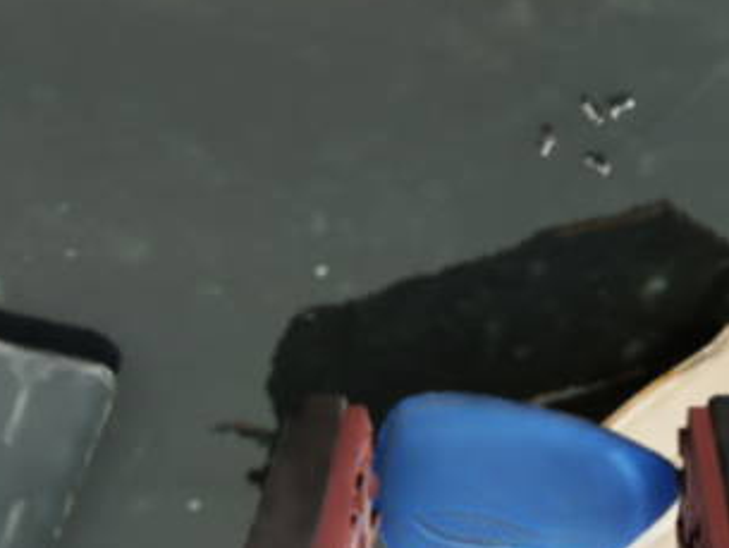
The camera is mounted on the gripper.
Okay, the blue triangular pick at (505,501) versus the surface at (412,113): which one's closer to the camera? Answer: blue triangular pick at (505,501)
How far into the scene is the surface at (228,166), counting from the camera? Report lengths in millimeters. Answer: 204
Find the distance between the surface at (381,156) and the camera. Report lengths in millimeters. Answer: 204
